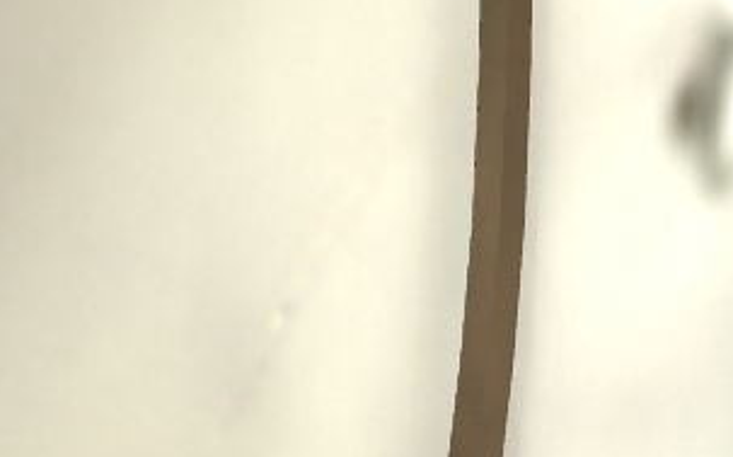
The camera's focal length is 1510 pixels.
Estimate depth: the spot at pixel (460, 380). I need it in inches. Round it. Around 5 inches.
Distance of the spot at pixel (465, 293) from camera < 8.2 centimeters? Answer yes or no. No.
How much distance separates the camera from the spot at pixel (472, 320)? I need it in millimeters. Around 118 millimeters.
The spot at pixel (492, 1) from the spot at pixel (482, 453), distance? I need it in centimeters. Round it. Around 4 centimeters.
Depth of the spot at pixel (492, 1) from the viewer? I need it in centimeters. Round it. Around 12 centimeters.
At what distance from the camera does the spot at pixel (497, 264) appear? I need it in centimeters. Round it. Around 12 centimeters.
